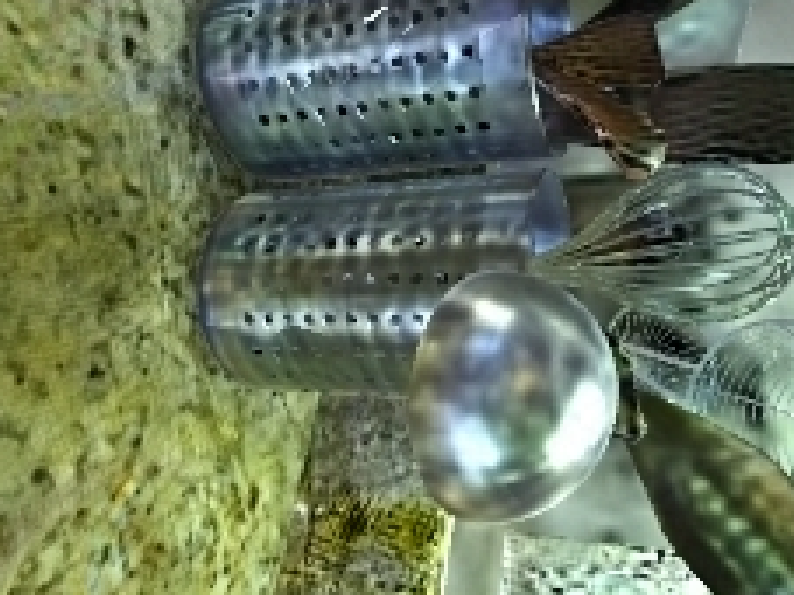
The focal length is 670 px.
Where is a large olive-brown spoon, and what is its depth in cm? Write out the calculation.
Position in the image: (708, 481)
Opposite edges: (674, 549), (779, 465)
Size in the image = √((779 - 674)² + (549 - 465)²) = 134 px
Actual size ≈ 5.3 cm
Depth = focal length × actual size / size in the image = 670 × 5.3 / 134 = 26.5 cm
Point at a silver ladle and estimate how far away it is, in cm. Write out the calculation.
Position in the image: (512, 453)
Opposite edges: (514, 269), (514, 520)
Size in the image = 520 - 269 = 251 px
Actual size ≈ 7.9 cm
Depth = focal length × actual size / size in the image = 670 × 7.9 / 251 = 21.1 cm
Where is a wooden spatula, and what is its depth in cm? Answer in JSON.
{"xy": [624, 36], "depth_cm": 33.0}
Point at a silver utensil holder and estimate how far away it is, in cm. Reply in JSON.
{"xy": [337, 5], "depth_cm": 32.4}
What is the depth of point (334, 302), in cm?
32.0
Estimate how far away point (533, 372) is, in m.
0.195
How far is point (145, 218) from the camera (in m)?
0.325
